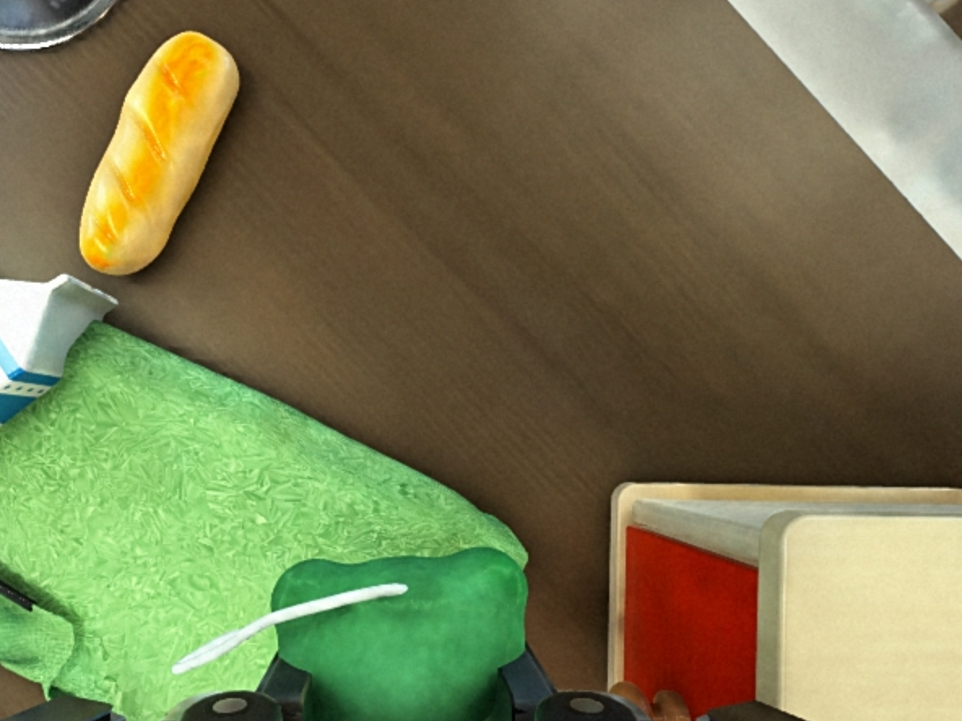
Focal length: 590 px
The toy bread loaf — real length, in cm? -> 10
